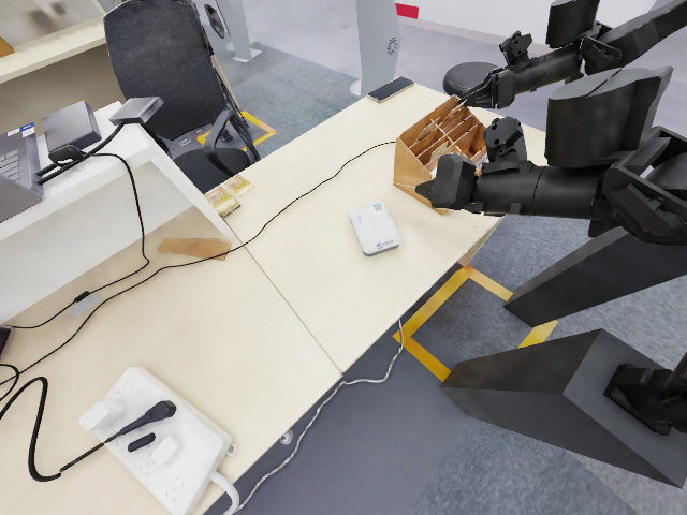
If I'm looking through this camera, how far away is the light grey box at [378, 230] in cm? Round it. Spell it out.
Forty-nine centimetres.
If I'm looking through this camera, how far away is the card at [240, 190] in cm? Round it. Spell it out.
Sixty-three centimetres.
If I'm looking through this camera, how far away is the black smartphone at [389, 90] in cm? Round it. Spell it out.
Seventy-nine centimetres.
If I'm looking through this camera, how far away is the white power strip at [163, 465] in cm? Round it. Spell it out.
Thirty-three centimetres.
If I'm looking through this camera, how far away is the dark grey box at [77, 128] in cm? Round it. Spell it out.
Thirty-six centimetres.
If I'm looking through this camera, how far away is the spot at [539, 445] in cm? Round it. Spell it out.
Eighty-six centimetres.
